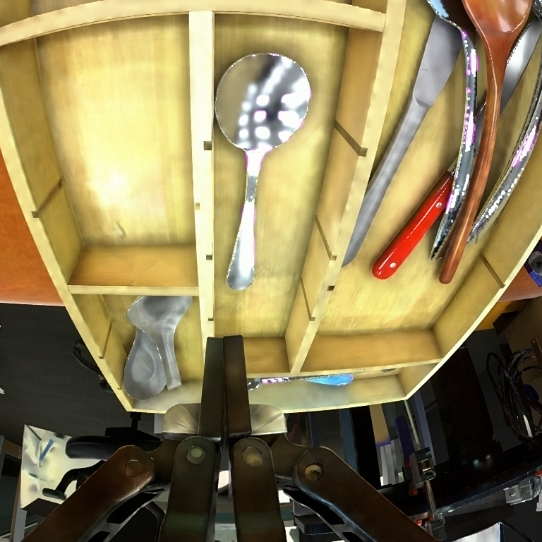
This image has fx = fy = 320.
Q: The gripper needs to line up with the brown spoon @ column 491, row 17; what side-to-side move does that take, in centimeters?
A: right by 11.5
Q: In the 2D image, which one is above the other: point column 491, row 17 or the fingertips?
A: point column 491, row 17
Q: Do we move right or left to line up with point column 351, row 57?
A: right
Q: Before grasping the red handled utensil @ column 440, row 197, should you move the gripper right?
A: yes
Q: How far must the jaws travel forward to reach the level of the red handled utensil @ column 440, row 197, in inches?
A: 2.9
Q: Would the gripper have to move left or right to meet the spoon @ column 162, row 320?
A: left
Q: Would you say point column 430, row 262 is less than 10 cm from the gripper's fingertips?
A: no
